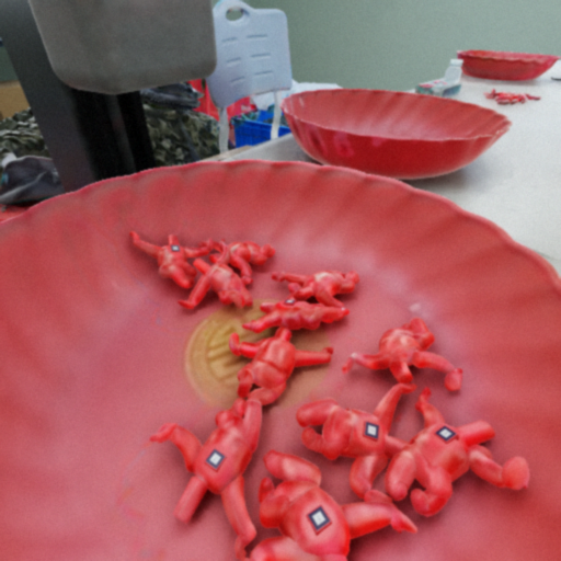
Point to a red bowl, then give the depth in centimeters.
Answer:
[495,65], 83.6 centimeters

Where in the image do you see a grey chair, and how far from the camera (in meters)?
[244, 63], 1.009 meters

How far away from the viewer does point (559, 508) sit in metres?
0.085

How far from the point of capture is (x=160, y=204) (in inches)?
8.41

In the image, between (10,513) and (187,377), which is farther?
(187,377)

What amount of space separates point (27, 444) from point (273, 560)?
9.6cm

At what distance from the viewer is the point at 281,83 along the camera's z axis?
1.123 m

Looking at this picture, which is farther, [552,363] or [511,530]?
[552,363]

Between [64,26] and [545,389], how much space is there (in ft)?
1.363

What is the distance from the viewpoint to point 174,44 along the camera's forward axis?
0.341 meters

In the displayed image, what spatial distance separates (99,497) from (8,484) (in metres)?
0.027

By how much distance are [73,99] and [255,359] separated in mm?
424

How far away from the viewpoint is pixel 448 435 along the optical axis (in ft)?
0.369

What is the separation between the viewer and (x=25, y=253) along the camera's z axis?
15.8 cm

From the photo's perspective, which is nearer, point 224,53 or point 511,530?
point 511,530

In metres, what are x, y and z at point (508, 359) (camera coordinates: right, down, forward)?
(0.093, 0.032, 0.135)

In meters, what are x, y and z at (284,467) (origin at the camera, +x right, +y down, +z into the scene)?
(0.001, 0.063, 0.112)

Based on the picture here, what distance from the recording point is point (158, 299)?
0.635ft

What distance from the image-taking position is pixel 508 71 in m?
0.836
